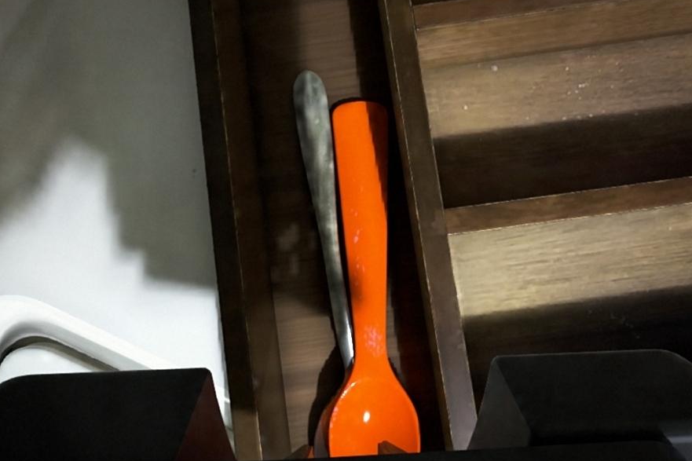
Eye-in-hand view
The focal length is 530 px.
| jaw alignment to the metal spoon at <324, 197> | 5 mm to the left, then 44 mm up |
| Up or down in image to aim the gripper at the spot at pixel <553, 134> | up |
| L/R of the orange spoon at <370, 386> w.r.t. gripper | right |
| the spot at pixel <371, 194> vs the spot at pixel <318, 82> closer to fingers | the spot at pixel <371, 194> |
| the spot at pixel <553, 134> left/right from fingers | 90 mm to the right |
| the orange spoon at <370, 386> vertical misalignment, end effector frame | 17 mm down |
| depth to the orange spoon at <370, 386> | 197 mm |
